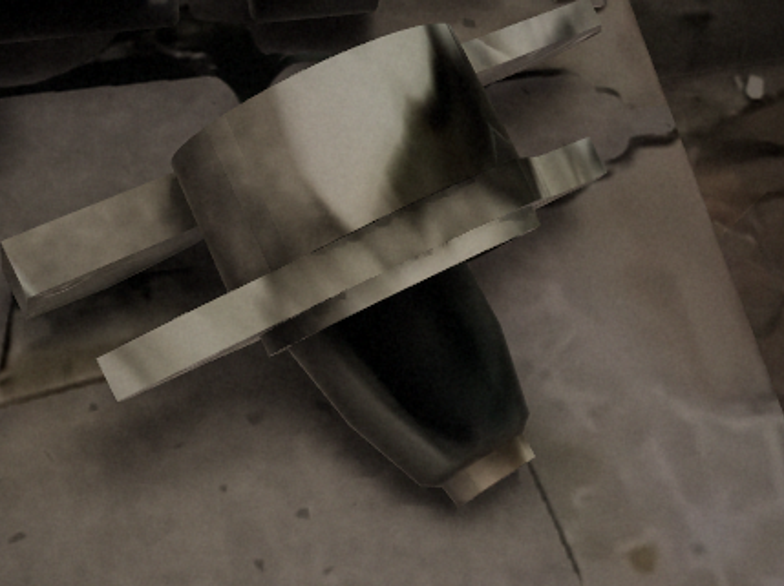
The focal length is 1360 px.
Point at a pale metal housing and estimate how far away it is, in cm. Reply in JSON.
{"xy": [339, 163], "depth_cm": 27.6}
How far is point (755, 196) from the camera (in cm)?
94.3
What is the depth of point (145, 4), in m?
0.365
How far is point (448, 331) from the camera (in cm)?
30.1
